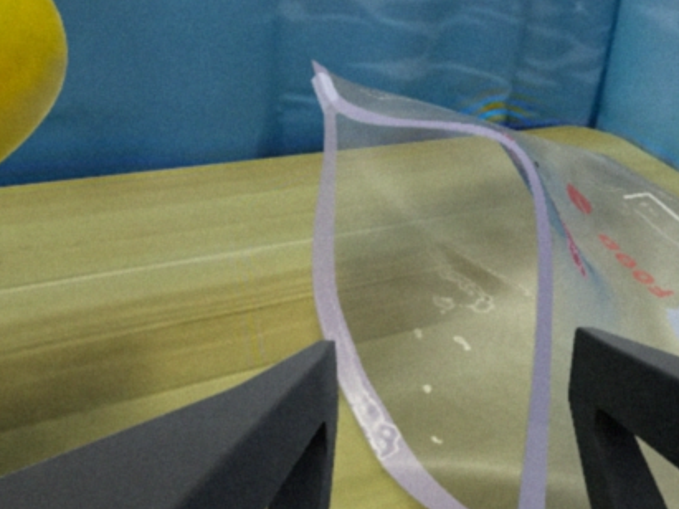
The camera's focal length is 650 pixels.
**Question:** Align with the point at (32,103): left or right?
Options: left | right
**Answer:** left

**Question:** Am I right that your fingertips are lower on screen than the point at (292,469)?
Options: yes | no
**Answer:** no

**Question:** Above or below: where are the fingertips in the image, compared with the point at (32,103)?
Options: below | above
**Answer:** below

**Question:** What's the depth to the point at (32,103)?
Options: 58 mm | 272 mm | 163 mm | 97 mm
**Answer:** 163 mm

